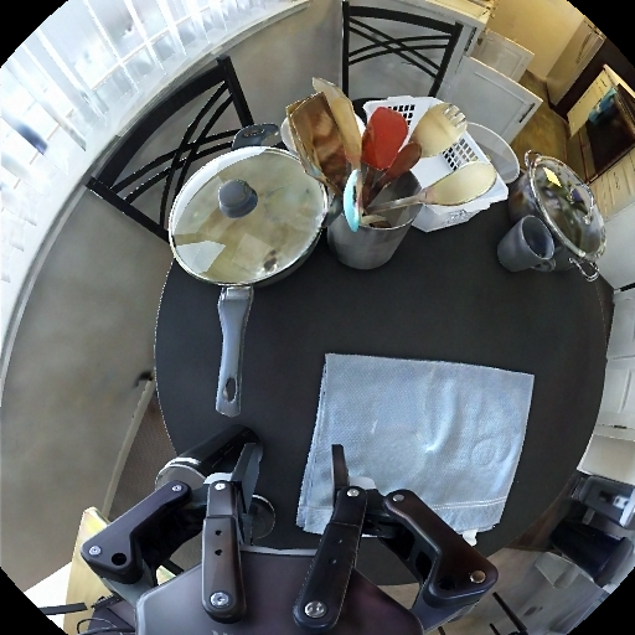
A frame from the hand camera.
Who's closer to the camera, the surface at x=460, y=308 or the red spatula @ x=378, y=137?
The nearer one is the red spatula @ x=378, y=137.
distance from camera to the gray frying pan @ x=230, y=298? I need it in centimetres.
The camera is 40.6cm from the gray frying pan @ x=230, y=298.
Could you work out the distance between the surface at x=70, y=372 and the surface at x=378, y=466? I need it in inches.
~35.8in
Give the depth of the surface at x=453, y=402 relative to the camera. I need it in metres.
Looks like 0.424m.
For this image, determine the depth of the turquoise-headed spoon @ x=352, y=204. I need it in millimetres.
It's 207mm away.
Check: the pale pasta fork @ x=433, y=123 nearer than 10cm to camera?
No.
